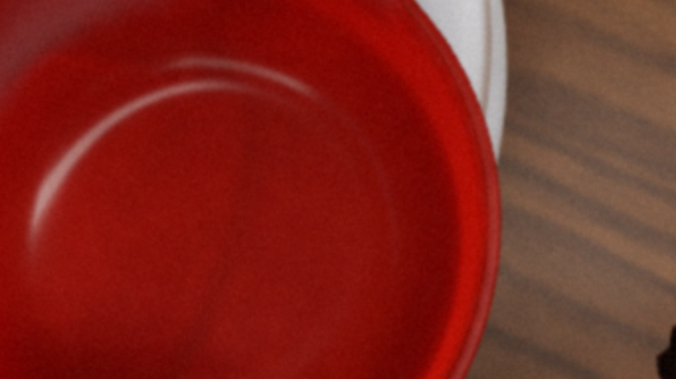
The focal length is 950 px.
Give me the range from the camera to pixel (536, 350).
Answer: Approximately 162 millimeters.
Checking: how far is the red scoop at (119, 291) from pixel (469, 220)?
Answer: Approximately 46 millimeters.
farther from camera: the red scoop at (119, 291) than pixel (673, 184)?
Answer: No.
Of pixel (469, 220) and pixel (623, 176), which lies nearer to the camera?
Answer: Pixel (469, 220).
